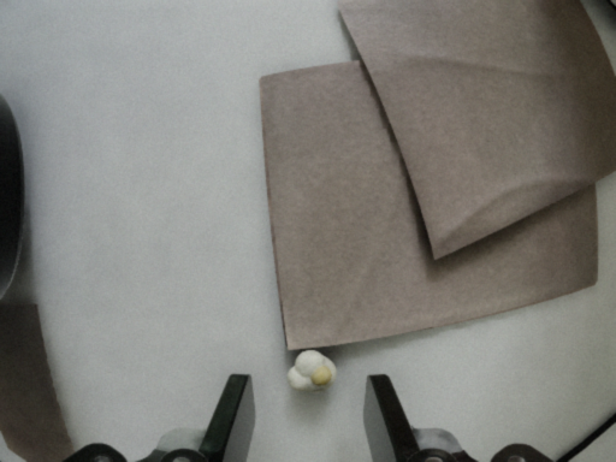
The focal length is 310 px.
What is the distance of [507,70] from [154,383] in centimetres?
21.1

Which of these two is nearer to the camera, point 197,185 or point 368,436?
point 368,436

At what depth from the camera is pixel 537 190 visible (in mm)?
103

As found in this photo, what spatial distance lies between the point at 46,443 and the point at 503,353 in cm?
30.3

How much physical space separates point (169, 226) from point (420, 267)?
0.098m

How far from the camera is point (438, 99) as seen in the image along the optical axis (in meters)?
0.101

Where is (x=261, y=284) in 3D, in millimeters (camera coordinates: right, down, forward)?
(-17, 20, 113)

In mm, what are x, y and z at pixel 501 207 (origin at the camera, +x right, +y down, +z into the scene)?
(76, -9, 103)

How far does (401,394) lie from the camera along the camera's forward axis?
119mm

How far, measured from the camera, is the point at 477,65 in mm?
99

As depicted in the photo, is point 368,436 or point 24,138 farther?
point 24,138

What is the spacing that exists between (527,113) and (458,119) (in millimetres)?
37

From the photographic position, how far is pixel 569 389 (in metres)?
0.122

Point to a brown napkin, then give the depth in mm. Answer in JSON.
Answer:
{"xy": [359, 264], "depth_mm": 108}

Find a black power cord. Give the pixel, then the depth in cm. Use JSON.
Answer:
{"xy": [572, 451], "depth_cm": 12.6}

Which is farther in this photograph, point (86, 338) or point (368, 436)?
point (86, 338)

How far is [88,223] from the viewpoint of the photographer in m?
0.110

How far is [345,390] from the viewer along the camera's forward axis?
0.119 meters

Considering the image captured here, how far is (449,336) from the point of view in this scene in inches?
4.57
